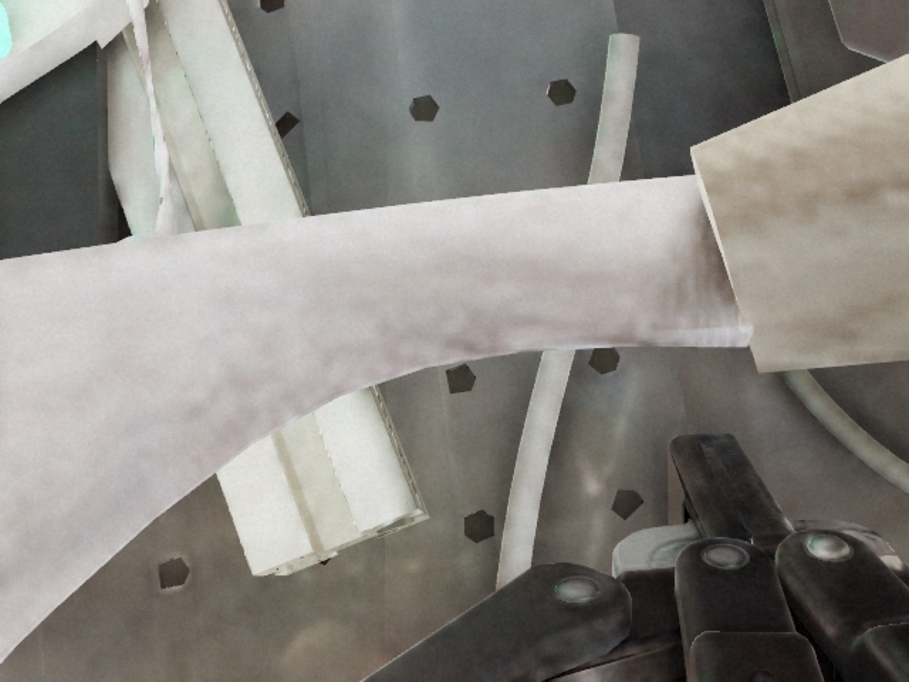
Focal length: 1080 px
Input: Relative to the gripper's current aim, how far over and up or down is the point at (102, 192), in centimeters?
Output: 9.1 cm to the left, 4.7 cm up
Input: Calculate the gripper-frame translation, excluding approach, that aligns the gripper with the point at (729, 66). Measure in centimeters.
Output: 1.6 cm to the right, 6.2 cm up
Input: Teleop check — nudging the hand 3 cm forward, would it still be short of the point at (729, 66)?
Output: yes
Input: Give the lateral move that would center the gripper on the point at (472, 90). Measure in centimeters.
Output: 3.6 cm to the left
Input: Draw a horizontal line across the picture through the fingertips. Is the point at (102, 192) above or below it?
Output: above
